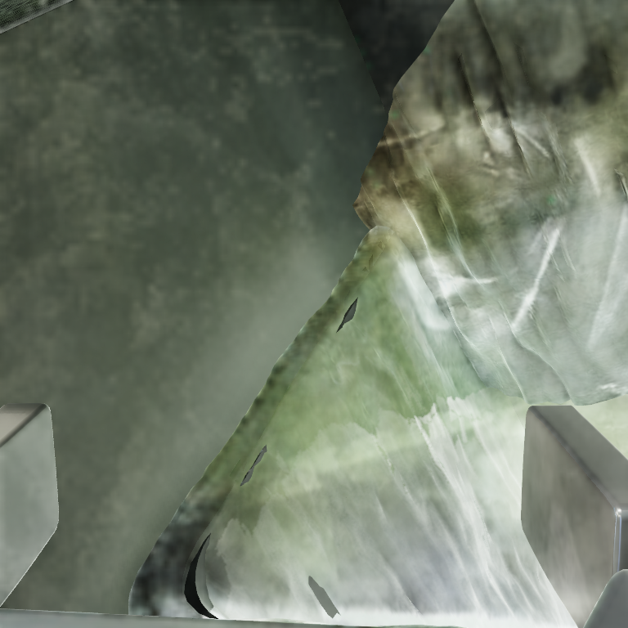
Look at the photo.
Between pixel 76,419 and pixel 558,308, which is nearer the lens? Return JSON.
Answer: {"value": "pixel 76,419"}
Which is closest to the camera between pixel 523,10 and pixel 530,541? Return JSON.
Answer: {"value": "pixel 530,541"}
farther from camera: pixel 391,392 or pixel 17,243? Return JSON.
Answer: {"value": "pixel 391,392"}
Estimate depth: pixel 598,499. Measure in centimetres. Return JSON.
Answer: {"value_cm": 9}
